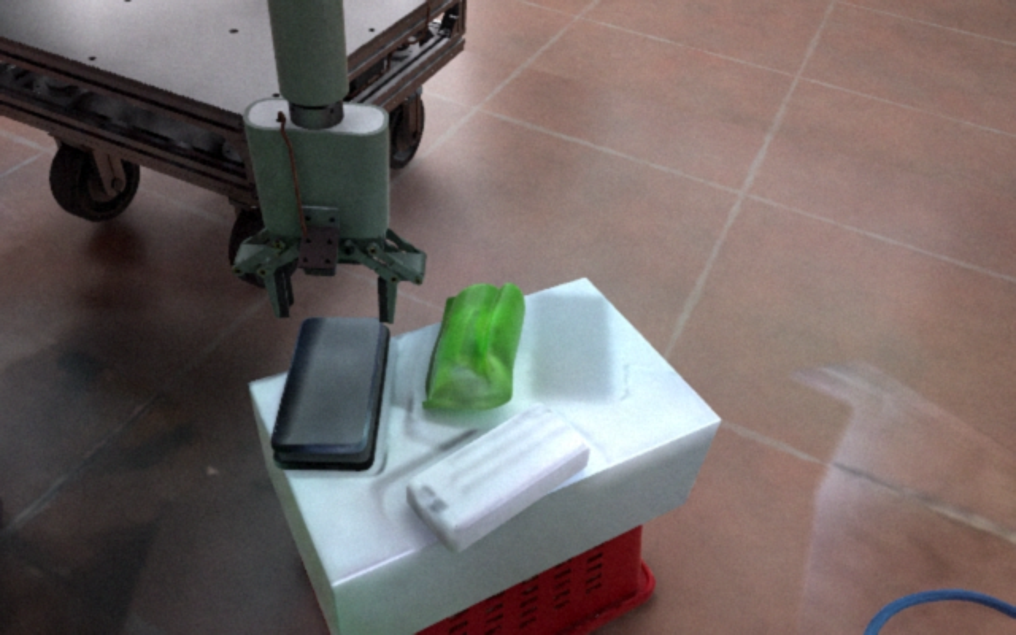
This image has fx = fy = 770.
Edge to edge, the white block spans 3in.
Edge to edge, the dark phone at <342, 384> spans 3in.
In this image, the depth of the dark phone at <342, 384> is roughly 26in.
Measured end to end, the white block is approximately 5in.
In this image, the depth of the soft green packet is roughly 26in.
